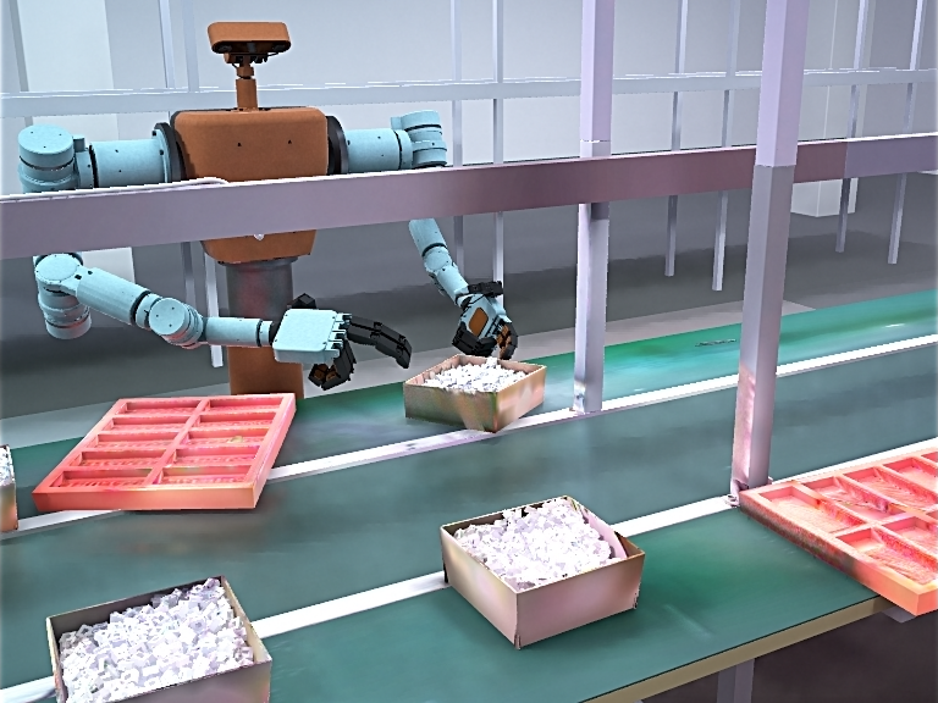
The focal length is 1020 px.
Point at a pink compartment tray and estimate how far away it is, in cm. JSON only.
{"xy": [152, 442], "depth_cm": 181.6}
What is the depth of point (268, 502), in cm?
162.7
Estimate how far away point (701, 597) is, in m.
1.324
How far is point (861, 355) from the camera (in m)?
2.320
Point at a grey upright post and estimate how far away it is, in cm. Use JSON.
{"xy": [756, 324], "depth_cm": 151.4}
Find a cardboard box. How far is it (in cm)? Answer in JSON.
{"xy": [505, 404], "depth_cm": 189.0}
